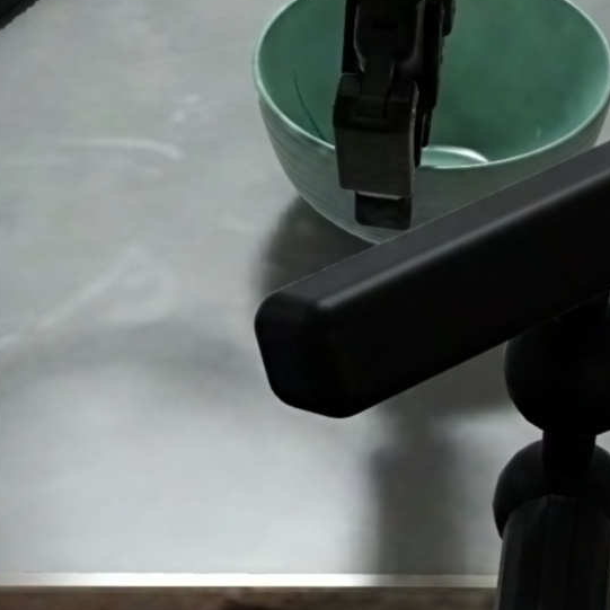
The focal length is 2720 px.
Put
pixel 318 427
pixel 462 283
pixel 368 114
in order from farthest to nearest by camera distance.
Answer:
1. pixel 318 427
2. pixel 368 114
3. pixel 462 283

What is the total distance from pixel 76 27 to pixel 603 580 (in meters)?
0.632

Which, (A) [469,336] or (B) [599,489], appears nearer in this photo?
(A) [469,336]

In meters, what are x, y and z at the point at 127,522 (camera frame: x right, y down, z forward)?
(-0.066, 0.081, 1.015)

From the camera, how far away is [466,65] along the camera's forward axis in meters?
1.188

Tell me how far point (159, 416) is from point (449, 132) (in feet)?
0.692

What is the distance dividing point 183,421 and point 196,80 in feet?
0.755

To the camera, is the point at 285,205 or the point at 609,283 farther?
the point at 285,205

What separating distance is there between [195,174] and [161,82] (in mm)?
71

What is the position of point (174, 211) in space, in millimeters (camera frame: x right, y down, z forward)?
(-56, -40, 1161)

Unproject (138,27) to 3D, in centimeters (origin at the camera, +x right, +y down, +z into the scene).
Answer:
(-7.8, -12.9, 126.8)

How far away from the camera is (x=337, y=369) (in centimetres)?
62.6

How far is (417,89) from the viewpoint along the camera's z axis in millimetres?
986

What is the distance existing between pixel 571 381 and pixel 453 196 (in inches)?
15.55

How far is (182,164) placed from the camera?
1187mm

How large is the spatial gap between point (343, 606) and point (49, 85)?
345 millimetres

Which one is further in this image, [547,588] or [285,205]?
[285,205]

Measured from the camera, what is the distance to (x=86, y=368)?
1082mm

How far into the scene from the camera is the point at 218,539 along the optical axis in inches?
39.68

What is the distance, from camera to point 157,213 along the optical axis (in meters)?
1.159

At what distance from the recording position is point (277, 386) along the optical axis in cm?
64.3

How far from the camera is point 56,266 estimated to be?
113.1cm

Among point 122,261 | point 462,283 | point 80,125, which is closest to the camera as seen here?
point 462,283
